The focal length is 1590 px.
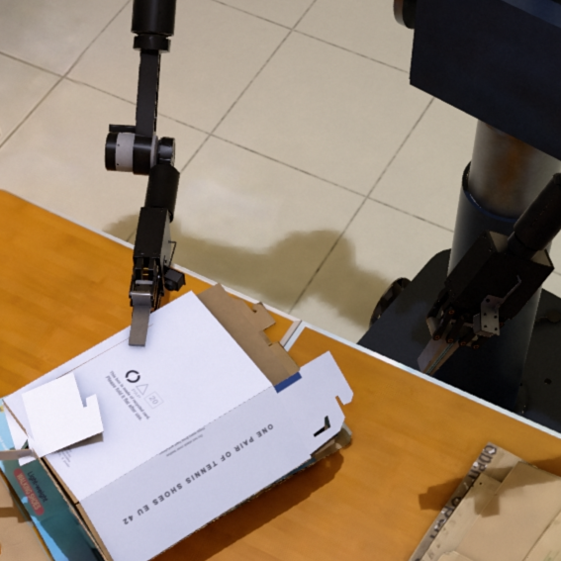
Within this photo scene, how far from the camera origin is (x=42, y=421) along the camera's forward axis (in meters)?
2.153

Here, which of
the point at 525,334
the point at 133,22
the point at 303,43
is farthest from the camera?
the point at 303,43

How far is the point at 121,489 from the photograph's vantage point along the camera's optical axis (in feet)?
6.902

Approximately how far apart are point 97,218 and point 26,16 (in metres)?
0.689

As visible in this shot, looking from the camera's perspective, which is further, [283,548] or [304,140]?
[304,140]

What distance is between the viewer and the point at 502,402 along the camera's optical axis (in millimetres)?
2800

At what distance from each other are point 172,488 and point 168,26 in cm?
72.8

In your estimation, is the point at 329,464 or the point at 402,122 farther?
the point at 402,122

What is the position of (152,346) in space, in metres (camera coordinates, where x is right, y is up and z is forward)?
(-0.178, -0.093, 2.230)

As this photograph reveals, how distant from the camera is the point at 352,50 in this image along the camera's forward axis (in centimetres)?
385.8

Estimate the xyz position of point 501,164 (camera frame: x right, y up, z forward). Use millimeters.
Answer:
(324, 170, 2339)

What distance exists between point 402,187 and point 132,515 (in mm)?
1636

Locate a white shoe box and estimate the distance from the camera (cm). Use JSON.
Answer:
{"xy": [200, 452], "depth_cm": 214.5}

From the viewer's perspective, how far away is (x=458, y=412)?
2.353 m

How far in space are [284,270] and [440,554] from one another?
1335mm

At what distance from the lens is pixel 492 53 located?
7.126ft

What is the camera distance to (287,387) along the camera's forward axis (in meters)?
2.198

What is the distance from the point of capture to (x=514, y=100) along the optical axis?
220.4 centimetres
